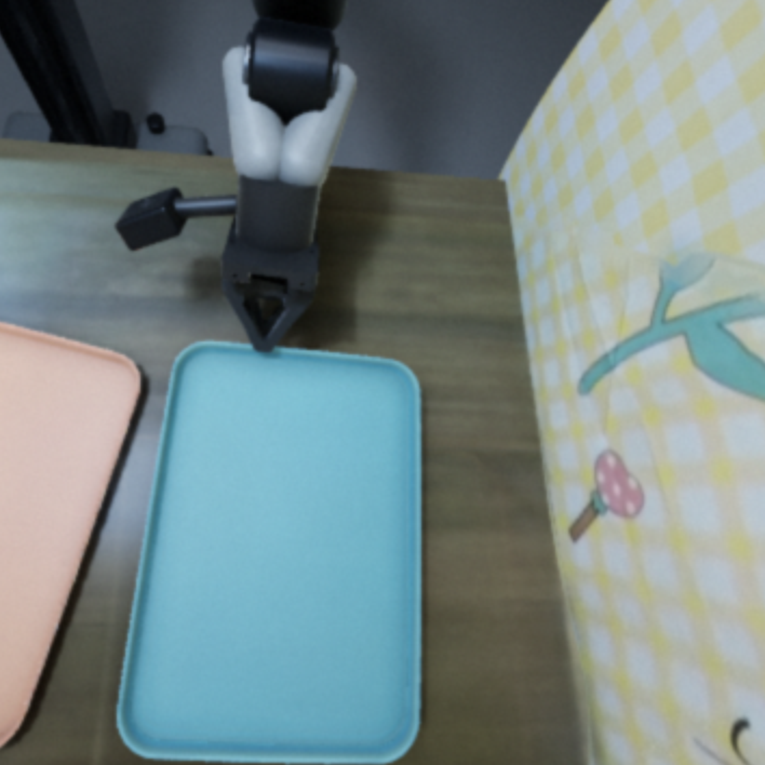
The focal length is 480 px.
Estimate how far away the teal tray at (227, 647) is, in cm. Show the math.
Physical size ≈ 22.0 cm
Edge pixels: (142, 548), (421, 561)
Size in pixels = √((421 - 142)² + (561 - 548)²) = 279 px
Distance from the camera = focal length · physical size / size in pixels = 480 · 22.0 / 279 = 37.8 cm
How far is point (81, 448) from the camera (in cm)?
40.5
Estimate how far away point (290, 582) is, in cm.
37.7
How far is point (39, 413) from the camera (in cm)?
40.9
